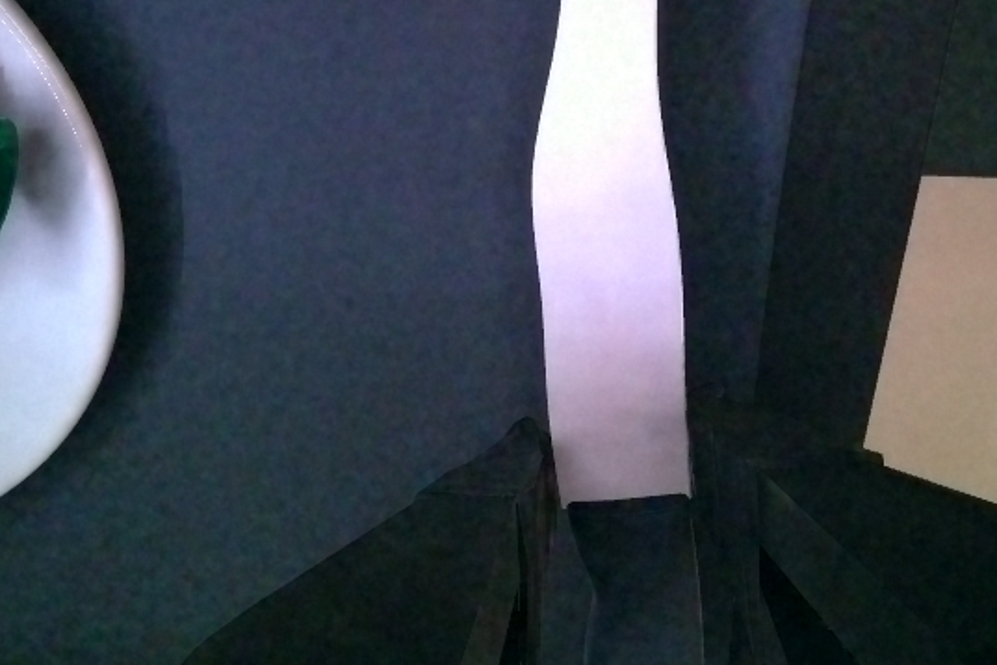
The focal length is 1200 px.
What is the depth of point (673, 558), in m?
0.144
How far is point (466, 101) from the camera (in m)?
0.155
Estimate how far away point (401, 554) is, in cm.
10.3
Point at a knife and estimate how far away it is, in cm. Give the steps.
Position in the image: (587, 108)
Edge pixels: (536, 259), (679, 250)
Size in pixels = √((679 - 536)² + (259 - 250)²) = 143 px
Physical size ≈ 1.6 cm
Depth = focal length × physical size / size in pixels = 1200 × 1.6 / 143 = 13.4 cm
